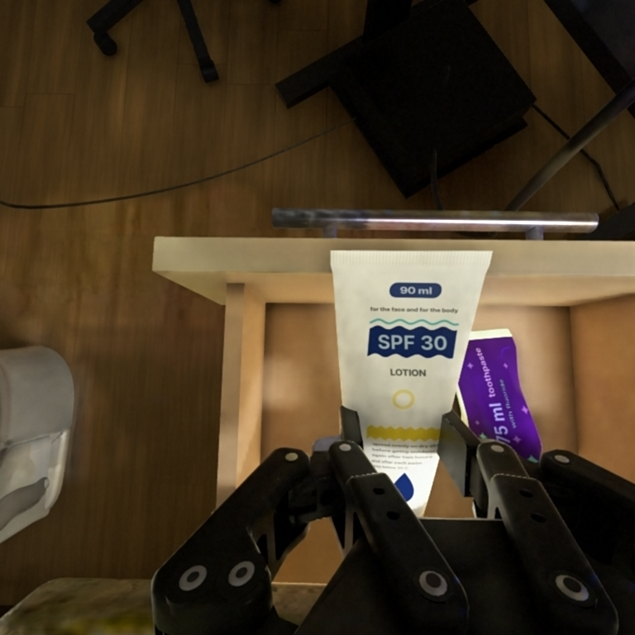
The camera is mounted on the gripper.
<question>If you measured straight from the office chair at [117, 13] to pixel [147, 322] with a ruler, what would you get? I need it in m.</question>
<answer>0.875 meters</answer>
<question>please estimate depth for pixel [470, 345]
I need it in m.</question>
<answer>0.251 meters</answer>
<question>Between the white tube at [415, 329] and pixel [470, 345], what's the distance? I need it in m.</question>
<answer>0.136 meters</answer>
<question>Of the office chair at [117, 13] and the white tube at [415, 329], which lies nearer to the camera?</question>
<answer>the white tube</answer>
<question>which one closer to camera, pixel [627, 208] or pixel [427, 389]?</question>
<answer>pixel [427, 389]</answer>
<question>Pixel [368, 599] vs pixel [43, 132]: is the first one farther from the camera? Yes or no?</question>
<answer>no</answer>
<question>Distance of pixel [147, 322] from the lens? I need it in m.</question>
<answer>0.961 meters</answer>
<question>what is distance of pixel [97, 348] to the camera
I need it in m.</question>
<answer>0.955 meters</answer>
